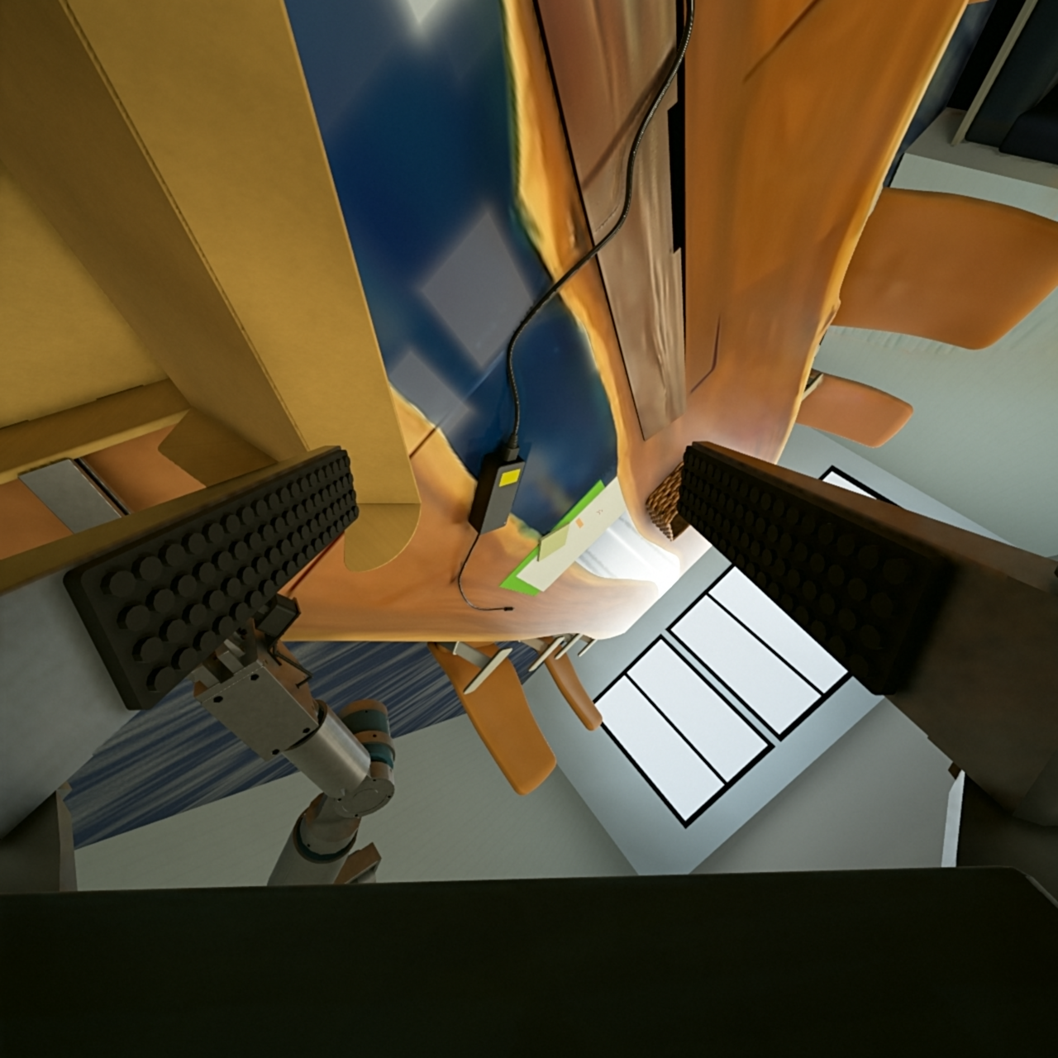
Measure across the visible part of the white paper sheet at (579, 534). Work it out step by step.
True size ≈ 29.9 cm
Edges: (529, 584), (621, 493)
Size in pixels = sqrt((621 - 529)^2 + (584 - 493)^2) = 129 px
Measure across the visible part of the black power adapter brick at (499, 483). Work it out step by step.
True size ≈ 5.6 cm
Edges: (478, 479), (517, 488)
Size in pixels = sqrt((517 - 478)^2 + (488 - 479)^2) = 40 px
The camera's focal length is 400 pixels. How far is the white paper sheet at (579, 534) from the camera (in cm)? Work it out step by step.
Depth = focal length * true size / size in pixels = 400 * 29.9 / 129 = 92.7 cm
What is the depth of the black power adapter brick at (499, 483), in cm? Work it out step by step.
Depth = focal length * true size / size in pixels = 400 * 5.6 / 40 = 56.0 cm
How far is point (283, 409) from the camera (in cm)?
15.7
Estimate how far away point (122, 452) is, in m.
0.27
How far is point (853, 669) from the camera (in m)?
0.06
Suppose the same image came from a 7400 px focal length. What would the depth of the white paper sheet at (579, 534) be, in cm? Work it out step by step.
Depth = focal length * true size / size in pixels = 7400 * 29.9 / 129 = 1715.2 cm
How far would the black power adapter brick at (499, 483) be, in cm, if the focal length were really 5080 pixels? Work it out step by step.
Depth = focal length * true size / size in pixels = 5080 * 5.6 / 40 = 711.2 cm
